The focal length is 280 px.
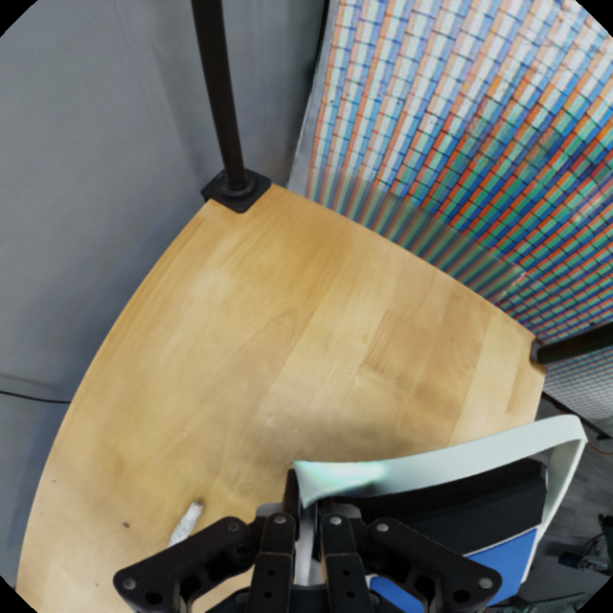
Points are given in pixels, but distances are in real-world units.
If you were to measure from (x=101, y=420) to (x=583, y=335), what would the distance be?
0.641 m

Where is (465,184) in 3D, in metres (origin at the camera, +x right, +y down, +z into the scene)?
(0.324, -0.249, 0.474)

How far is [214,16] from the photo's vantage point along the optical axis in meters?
0.139

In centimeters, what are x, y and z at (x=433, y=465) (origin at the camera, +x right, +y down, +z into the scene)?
(5.6, 7.1, 10.2)

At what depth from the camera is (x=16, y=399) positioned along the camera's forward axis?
0.926 ft

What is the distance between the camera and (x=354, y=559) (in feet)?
0.212

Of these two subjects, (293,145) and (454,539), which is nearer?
(454,539)

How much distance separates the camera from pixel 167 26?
199 mm

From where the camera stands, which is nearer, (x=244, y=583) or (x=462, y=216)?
(x=244, y=583)

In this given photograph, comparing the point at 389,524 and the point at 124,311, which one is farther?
the point at 124,311

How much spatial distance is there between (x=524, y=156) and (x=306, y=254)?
0.442m

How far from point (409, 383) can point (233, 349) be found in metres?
0.214

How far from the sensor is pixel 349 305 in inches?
13.50

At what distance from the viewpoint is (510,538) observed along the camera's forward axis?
99mm

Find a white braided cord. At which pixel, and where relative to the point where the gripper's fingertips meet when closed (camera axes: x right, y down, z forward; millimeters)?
(183,528), offset (-138, 150, 91)

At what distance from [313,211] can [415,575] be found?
0.399m

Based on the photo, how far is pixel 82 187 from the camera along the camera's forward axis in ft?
0.882

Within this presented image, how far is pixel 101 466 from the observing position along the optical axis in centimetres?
24.8
